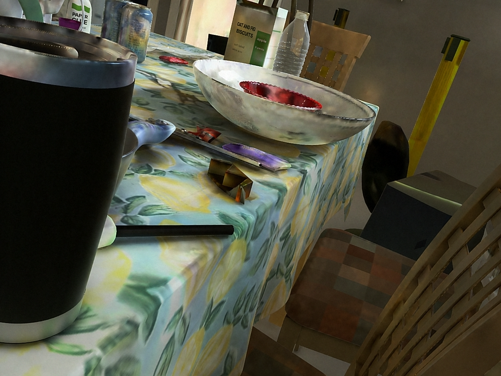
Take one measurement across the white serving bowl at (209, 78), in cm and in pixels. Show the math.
Physical size ≈ 27.3 cm
Edge pixels: (196, 82), (362, 130)
Apparent size = √((362 − 196)² + (130 − 82)²) = 173 px
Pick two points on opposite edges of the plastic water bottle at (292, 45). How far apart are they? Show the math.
Physical size ≈ 6.1 cm
Edge pixels: (279, 42), (307, 50)
Apparent size = √((307 − 279)² + (50 − 42)²) = 29 px
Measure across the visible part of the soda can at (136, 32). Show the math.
Physical size ≈ 6.5 cm
Edge pixels: (119, 30), (149, 35)
Apparent size = √((149 − 119)² + (35 − 30)²) = 30 px
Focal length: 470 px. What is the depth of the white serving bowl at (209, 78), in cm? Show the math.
Depth = focal length × physical size ÷ apparent size = 470 × 27.3 ÷ 173 = 74.2 cm
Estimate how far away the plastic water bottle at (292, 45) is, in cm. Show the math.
Depth = focal length × physical size ÷ apparent size = 470 × 6.1 ÷ 29 = 98.9 cm
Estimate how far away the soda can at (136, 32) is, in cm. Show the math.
Depth = focal length × physical size ÷ apparent size = 470 × 6.5 ÷ 30 = 101.8 cm
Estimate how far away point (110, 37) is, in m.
1.077
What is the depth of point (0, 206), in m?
0.220
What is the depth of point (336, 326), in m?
0.950
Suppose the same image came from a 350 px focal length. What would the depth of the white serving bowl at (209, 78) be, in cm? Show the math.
Depth = focal length × physical size ÷ apparent size = 350 × 27.3 ÷ 173 = 55.2 cm
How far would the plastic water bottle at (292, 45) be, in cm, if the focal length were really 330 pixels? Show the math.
Depth = focal length × physical size ÷ apparent size = 330 × 6.1 ÷ 29 = 69.4 cm
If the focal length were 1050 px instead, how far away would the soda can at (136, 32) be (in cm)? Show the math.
Depth = focal length × physical size ÷ apparent size = 1050 × 6.5 ÷ 30 = 227.5 cm
